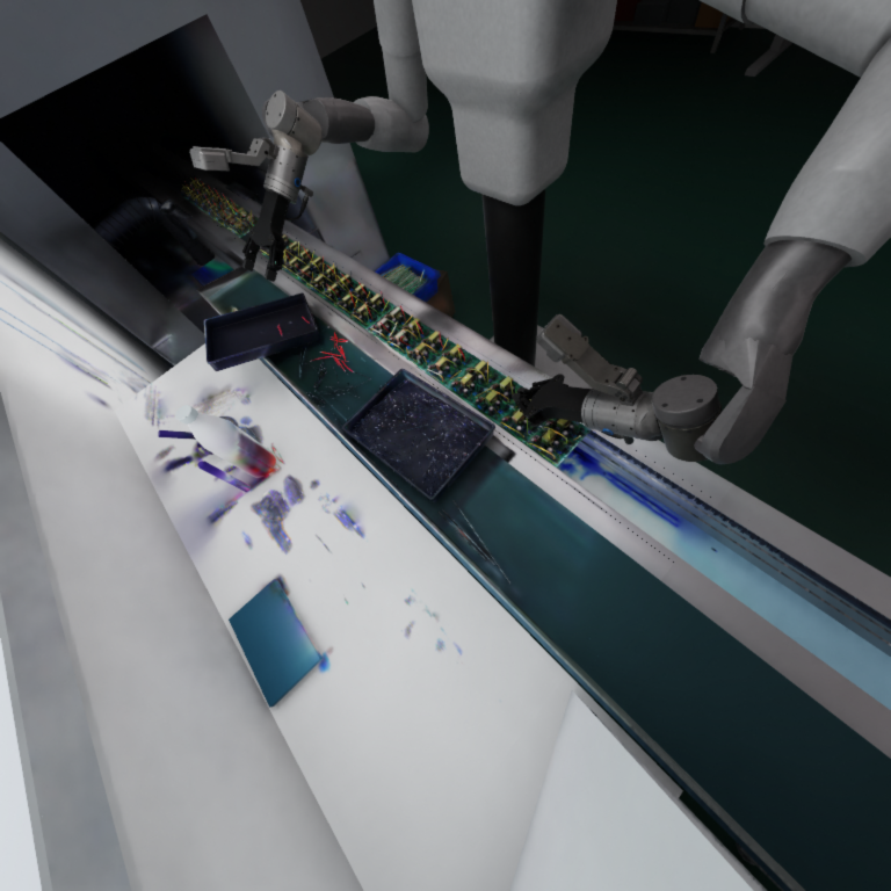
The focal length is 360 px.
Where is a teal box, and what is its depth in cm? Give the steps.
Position in the image: (266, 653)
Endpoints: (248, 601), (296, 683)
Span in pixels = sqrt((296 - 248)**2 + (683 - 601)**2) = 95 px
Real span ~ 16.9 cm
Distance from the camera = focal length * real span / span in pixels = 360 * 16.9 / 95 = 64.0 cm
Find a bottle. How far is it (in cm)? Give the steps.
Position in the image: (232, 449)
Endpoints: (177, 410), (273, 468)
Span in pixels = sqrt((273 - 177)**2 + (468 - 410)**2) = 112 px
Real span ~ 21.5 cm
Distance from the camera = focal length * real span / span in pixels = 360 * 21.5 / 112 = 69.1 cm
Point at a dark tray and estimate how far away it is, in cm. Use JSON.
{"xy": [401, 376], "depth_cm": 71.0}
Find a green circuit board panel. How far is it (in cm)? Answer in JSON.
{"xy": [334, 289], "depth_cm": 90.6}
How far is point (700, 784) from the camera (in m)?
0.39
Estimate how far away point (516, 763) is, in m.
0.48
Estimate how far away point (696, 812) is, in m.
0.92
